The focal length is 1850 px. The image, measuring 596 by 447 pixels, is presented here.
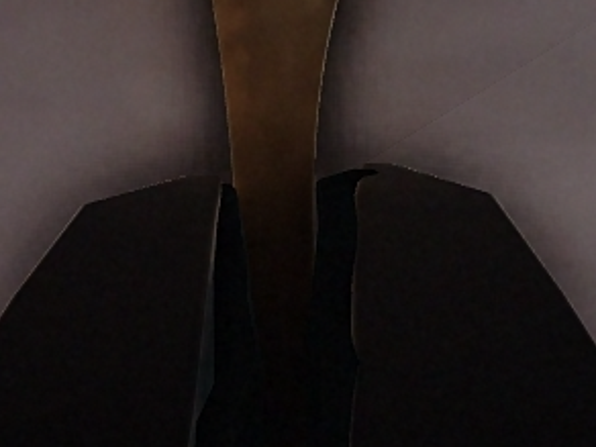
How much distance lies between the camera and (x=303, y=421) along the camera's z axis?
12.1cm

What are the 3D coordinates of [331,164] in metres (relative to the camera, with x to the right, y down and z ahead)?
(0.002, -0.004, 0.131)

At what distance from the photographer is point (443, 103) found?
13.2 centimetres

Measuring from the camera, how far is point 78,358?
0.096 meters

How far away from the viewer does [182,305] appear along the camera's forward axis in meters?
0.101

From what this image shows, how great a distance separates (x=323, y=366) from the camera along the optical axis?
9.5 cm

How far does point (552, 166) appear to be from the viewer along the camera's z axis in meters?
0.132

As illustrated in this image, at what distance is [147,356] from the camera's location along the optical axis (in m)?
0.097

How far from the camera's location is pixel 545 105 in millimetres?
132

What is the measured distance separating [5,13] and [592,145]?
0.043 meters

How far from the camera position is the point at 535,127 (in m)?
0.132

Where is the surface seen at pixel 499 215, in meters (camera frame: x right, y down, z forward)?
(0.012, 0.000, 0.109)

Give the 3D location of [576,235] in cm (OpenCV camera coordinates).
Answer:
(2.0, 0.1, 13.1)
